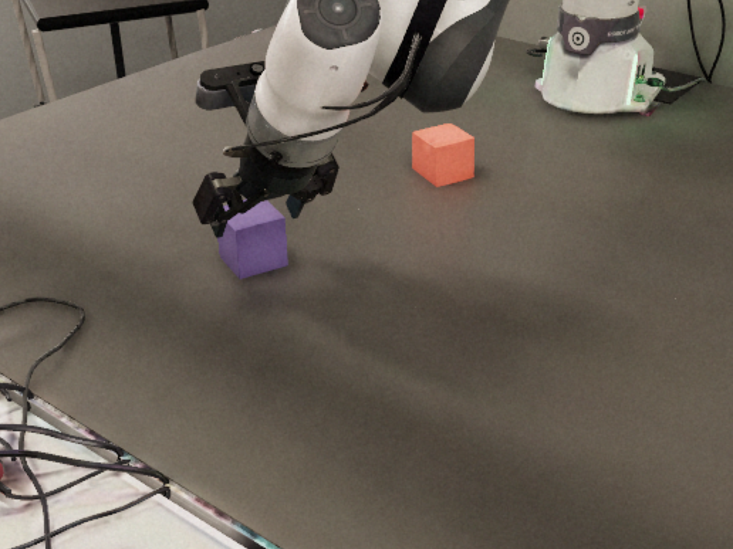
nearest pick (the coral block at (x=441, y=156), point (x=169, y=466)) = Point (x=169, y=466).
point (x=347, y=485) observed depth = 0.85m.
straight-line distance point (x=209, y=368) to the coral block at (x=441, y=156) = 0.48m.
